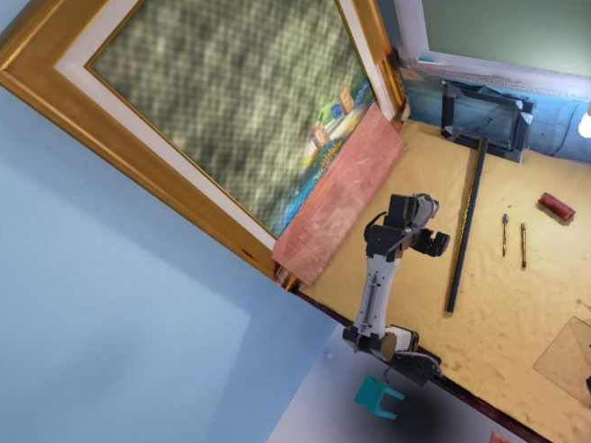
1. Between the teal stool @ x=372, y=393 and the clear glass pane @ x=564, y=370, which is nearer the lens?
the clear glass pane
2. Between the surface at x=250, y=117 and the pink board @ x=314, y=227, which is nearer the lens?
the surface at x=250, y=117
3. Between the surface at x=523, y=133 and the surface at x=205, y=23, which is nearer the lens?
the surface at x=205, y=23
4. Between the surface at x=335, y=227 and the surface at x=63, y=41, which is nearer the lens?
the surface at x=63, y=41
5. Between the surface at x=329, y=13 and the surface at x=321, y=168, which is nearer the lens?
the surface at x=329, y=13
